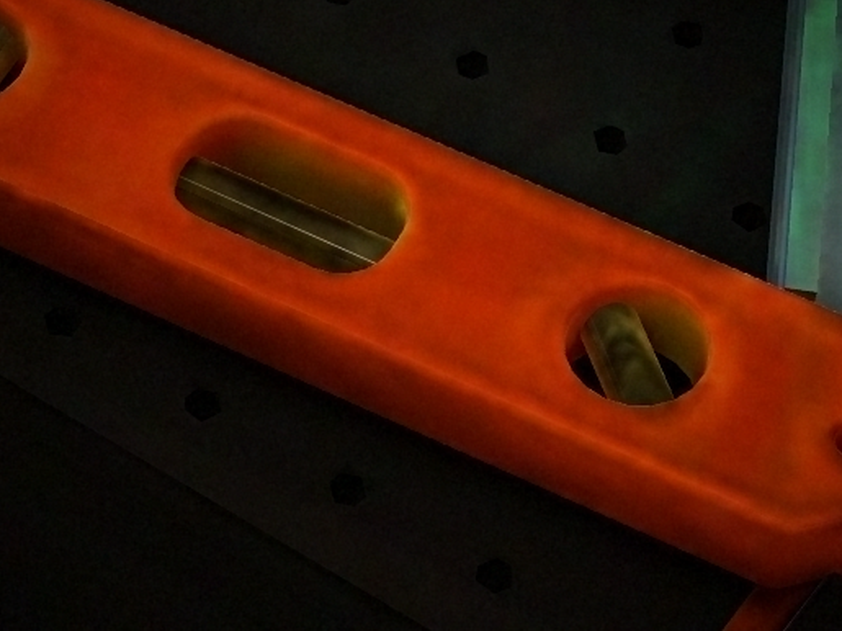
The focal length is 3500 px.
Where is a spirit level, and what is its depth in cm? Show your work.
Location: (162, 201)
Opposite edges: (366, 410), (474, 158)
Apparent span = √((474 - 366)² + (410 - 158)²) = 274 px
True span ≈ 4.1 cm
Distance from the camera = focal length · true span / apparent span = 3500 · 4.1 / 274 = 52.4 cm
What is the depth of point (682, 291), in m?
0.507
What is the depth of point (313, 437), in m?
0.516
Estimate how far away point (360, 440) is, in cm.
51.7
